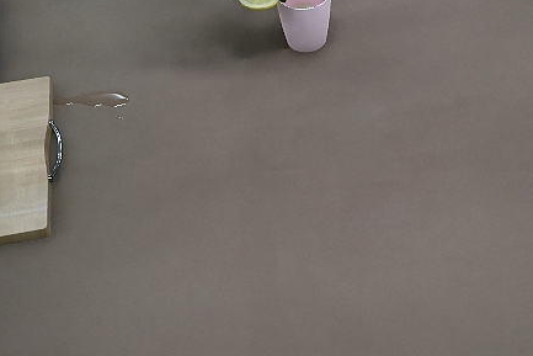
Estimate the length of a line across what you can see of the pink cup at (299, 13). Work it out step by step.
True size ≈ 6.6 cm
Opposite edges: (279, 13), (329, 13)
Size in the image = 329 - 279 = 50 px
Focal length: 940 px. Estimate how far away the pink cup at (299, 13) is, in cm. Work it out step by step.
Depth = focal length · true size / size in the image = 940 · 6.6 / 50 = 124.1 cm
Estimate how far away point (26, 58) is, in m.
1.302
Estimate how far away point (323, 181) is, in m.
1.137
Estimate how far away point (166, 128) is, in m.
1.204
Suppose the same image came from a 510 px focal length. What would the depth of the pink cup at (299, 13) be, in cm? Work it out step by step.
Depth = focal length · true size / size in the image = 510 · 6.6 / 50 = 67.3 cm
